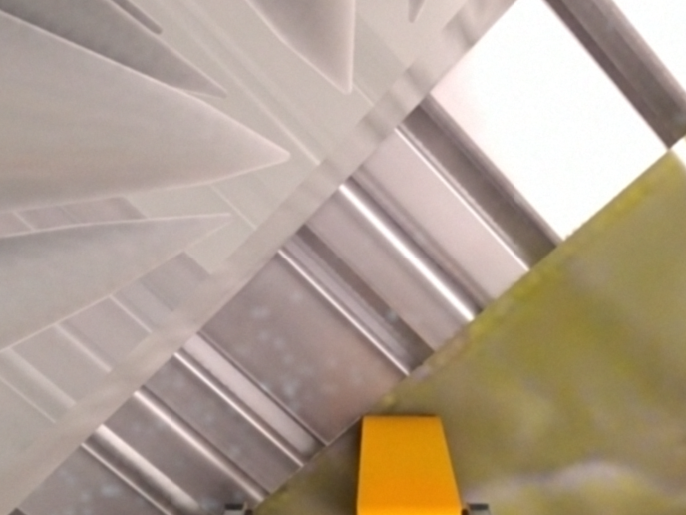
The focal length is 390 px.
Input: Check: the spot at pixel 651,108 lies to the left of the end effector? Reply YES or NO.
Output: NO
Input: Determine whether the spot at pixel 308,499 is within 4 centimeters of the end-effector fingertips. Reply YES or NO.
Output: YES
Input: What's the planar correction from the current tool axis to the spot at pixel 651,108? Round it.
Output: You'd move 0.07 meters to the right and 0.09 meters up.
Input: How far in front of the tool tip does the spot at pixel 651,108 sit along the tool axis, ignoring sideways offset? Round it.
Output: 0.04 meters in the pointing direction.
